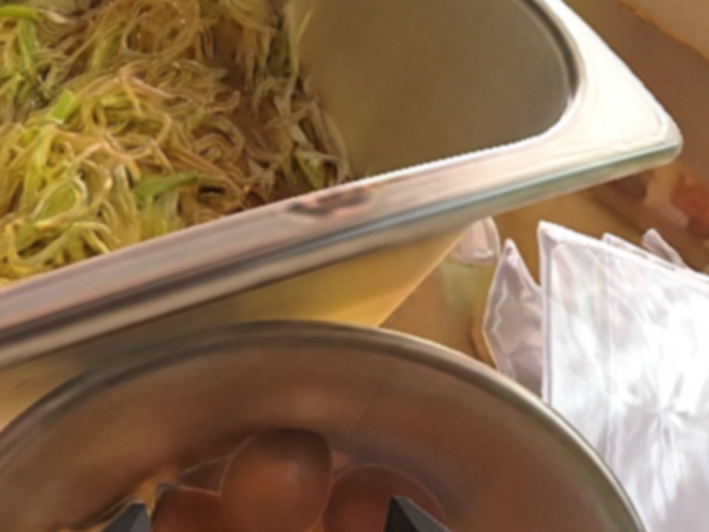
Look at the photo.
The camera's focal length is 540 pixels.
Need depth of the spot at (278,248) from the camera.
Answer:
Approx. 0.080 meters.
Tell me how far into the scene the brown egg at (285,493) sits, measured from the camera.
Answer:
Approx. 0.158 meters.
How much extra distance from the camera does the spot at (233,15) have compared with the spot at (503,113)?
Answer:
Approx. 0.116 meters.
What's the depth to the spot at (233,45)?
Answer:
Approx. 0.285 meters.
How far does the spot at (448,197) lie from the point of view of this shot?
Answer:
Approx. 0.091 meters.
